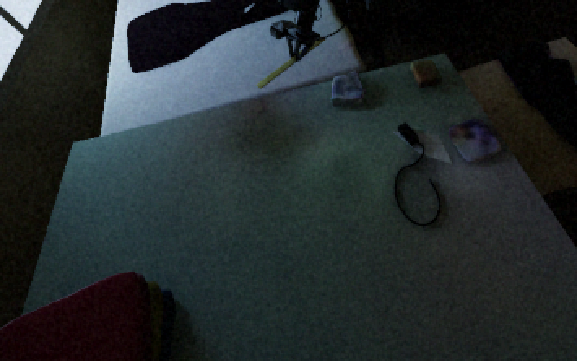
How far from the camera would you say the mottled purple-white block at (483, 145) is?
Approximately 83.5 cm
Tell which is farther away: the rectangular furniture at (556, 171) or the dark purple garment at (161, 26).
The dark purple garment
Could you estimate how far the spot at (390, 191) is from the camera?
Approximately 87.0 cm
